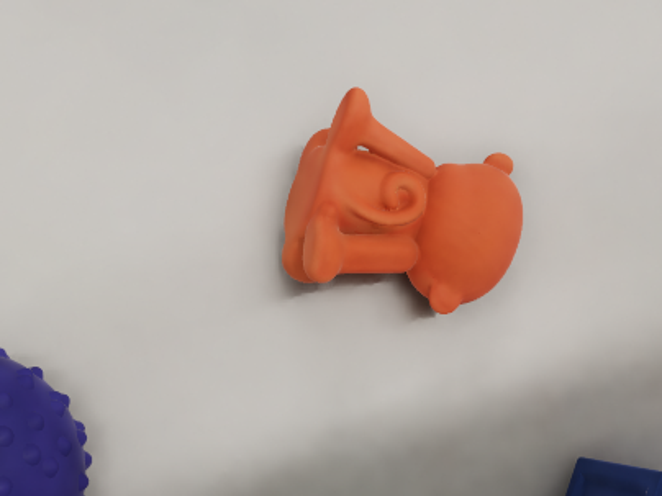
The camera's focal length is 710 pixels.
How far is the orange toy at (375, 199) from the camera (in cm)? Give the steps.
Physical size ≈ 8.1 cm
Edge pixels: (296, 173), (517, 247)
Size in the image = sqrt((517 - 296)^2 + (247 - 173)^2) = 233 px
Distance from the camera = focal length * physical size / size in the image = 710 * 8.1 / 233 = 24.7 cm
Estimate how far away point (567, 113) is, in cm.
28.1
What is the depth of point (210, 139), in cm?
28.0
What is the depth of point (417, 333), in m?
0.27
